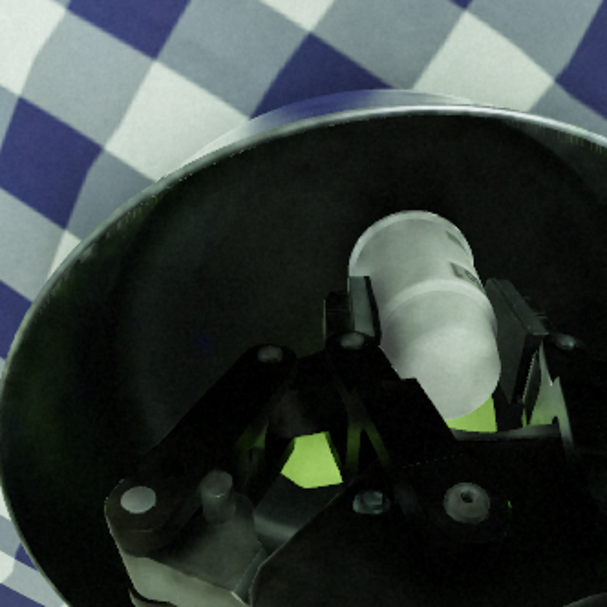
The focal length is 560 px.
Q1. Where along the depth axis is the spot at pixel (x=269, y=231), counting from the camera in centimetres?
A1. 21.5 cm

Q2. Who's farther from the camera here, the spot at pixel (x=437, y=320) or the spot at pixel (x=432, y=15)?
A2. the spot at pixel (x=432, y=15)

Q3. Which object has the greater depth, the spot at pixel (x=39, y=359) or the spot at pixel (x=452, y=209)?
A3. the spot at pixel (x=452, y=209)

